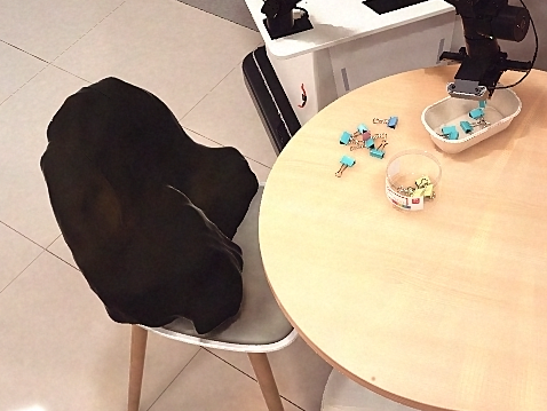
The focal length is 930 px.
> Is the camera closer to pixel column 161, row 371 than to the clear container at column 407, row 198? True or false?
False.
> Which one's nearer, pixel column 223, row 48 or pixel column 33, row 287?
The nearer to the camera, of pixel column 223, row 48 and pixel column 33, row 287, is pixel column 33, row 287.
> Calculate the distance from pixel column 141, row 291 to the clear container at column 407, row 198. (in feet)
The distance separating pixel column 141, row 291 and the clear container at column 407, row 198 is roughly 1.9 feet.
